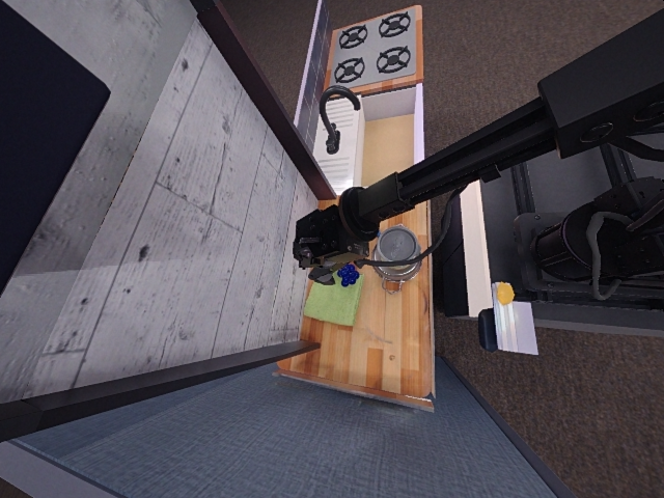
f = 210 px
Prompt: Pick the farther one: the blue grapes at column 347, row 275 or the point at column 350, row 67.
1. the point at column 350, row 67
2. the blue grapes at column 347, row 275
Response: 1

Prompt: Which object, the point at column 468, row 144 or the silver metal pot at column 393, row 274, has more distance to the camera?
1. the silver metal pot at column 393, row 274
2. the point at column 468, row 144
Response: 1

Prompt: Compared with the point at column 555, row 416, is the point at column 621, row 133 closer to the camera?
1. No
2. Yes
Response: 2

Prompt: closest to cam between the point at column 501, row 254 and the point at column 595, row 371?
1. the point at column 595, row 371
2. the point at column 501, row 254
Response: 2

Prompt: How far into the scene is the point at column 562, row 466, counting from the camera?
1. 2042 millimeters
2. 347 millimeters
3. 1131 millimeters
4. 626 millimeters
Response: 4

